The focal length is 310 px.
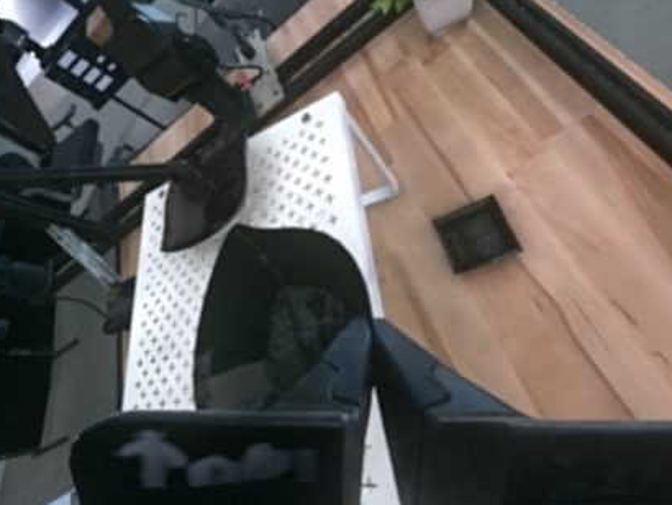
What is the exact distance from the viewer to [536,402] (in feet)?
0.81

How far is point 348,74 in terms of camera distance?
440 millimetres

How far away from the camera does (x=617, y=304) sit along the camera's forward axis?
23.5 cm

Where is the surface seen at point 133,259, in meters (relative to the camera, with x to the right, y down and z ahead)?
(-0.376, 0.009, 0.594)

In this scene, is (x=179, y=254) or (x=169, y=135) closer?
(x=179, y=254)

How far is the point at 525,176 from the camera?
11.43 inches

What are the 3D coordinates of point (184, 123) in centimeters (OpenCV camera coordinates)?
(-30.4, -26.7, 63.1)

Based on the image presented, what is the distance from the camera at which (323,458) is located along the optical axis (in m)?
0.03

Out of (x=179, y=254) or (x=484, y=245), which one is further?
(x=484, y=245)

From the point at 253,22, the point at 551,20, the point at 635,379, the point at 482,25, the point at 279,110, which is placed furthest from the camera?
the point at 253,22

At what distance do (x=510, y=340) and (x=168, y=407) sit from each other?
281 mm

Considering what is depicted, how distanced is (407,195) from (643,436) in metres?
0.34

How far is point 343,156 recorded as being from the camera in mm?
209

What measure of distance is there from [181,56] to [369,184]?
0.28m

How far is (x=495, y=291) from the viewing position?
280 millimetres

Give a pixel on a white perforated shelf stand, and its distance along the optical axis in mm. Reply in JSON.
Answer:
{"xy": [338, 122], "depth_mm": 219}

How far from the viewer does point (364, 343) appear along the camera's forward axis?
0.263 ft

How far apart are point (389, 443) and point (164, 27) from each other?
48.0cm
